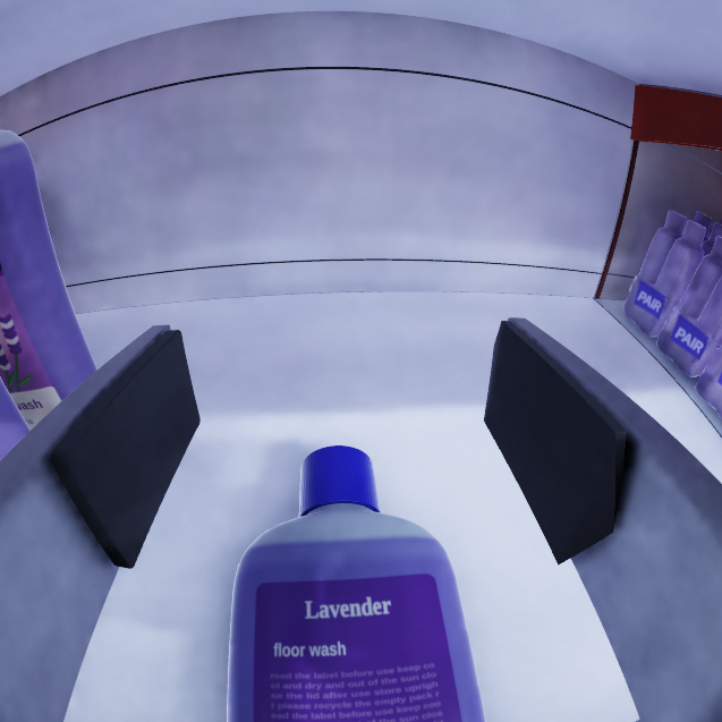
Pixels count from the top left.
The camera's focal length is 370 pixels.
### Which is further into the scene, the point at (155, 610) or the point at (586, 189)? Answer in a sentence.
The more distant is the point at (586, 189).

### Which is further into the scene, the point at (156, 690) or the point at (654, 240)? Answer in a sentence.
The more distant is the point at (654, 240).

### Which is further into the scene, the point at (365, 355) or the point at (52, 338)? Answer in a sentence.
The more distant is the point at (365, 355).

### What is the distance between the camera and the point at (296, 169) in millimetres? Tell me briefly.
323 mm, roughly.

